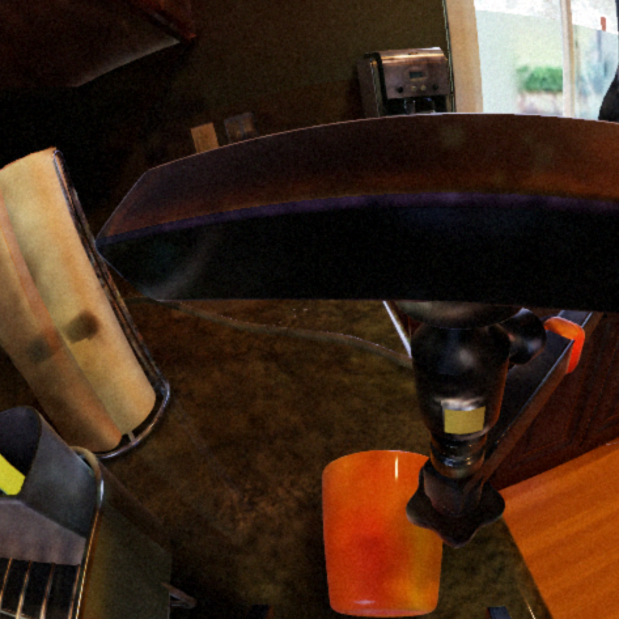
The power cord near (x=212, y=318) and the spot at pixel (x=563, y=462): which one is nearer to the camera?

power cord near (x=212, y=318)

How far would I have to move to get from the paper towel roll near (x=41, y=261) to the spot at pixel (x=160, y=189) in a straight line? (Unit: inches)

10.4

Say whether the paper towel stand near (x=72, y=190) is located less than 6.6 inches from the camera that shot this.

No

What is the Euclidean distance between the paper towel stand near (x=72, y=190) and the spot at pixel (x=224, y=424)? (Unit: inches)

10.4

Determine the additional camera distance of the spot at pixel (x=131, y=463) over the spot at pixel (x=312, y=263). (Unit: inches)

10.0

Distance of the spot at pixel (x=131, y=463) relative to the power cord near (x=212, y=318)? (Unit: inches)

6.9

Please compare the paper towel roll near (x=41, y=261) and the spot at pixel (x=224, y=424) and say which is nearer to the camera.

paper towel roll near (x=41, y=261)

